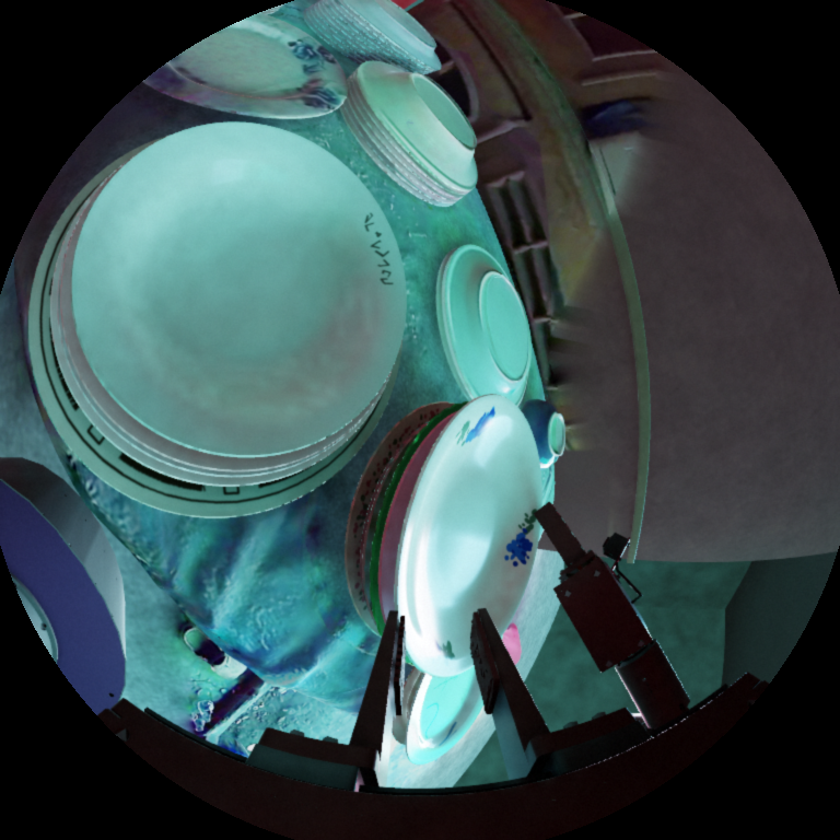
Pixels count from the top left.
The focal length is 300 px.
How far in the gripper's pointing direction does point (466,640) lie beyond the fingertips? Round it. Write numbers in words.
ten centimetres
How far in the gripper's pointing direction does the green plate near (418,439) lie beyond the fingertips? Round it. Write numbers in words.
eight centimetres
How far in the gripper's pointing direction does the upturned soup dish near (427,136) lie beyond the fingertips? Round it. Write numbers in words.
ten centimetres
How far in the gripper's pointing direction does the floral rim plate near (327,96) lie beyond the fingertips? Round it. Write numbers in words.
four centimetres
How far in the gripper's pointing direction does the upturned plate near (496,314) lie beyond the fingertips? Round it. Write numbers in words.
twenty-three centimetres
How far in the gripper's pointing direction does point (316,409) lie beyond the fingertips? Round it. Write numbers in words.
three centimetres
How far is point (516,360) from my fingertips? Round it. Write numbers in words.
thirty-five centimetres
how much do we translate the arm in the plane normal to the approach direction to target the upturned plate near (496,314)
Round it. Write numbers in words.
nine centimetres to the right, twenty-three centimetres up
